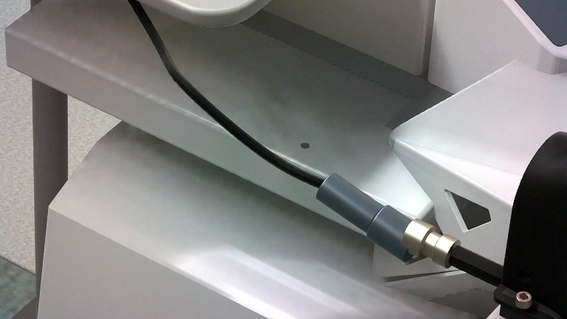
(1) Depth of the point at 309,295 from the viewer?
A: 145 cm
B: 66 cm
Solution: A: 145 cm
(2) What's the depth of the point at 504,131 in this frame?
A: 84 cm
B: 52 cm
C: 136 cm
Solution: C: 136 cm
(3) how far the point at 504,131 from the point at 203,97
A: 36 cm
B: 16 cm
C: 10 cm
D: 24 cm
Solution: D: 24 cm
(4) What's the camera depth reading for the point at 475,43?
A: 138 cm
B: 248 cm
Solution: A: 138 cm
(5) Is the point at 203,97 more in the foreground than the point at 49,12?
A: No
B: Yes
Solution: B: Yes
(6) Estimate the camera's range to the point at 207,145.
A: 83 cm
B: 235 cm
C: 396 cm
D: 140 cm
Solution: D: 140 cm
(7) The point at 176,286: more than 240 cm from the lens or not?
A: No
B: Yes
Solution: A: No
(8) How far from the point at 207,145 is the point at 475,43?
A: 30 cm
B: 19 cm
Solution: B: 19 cm
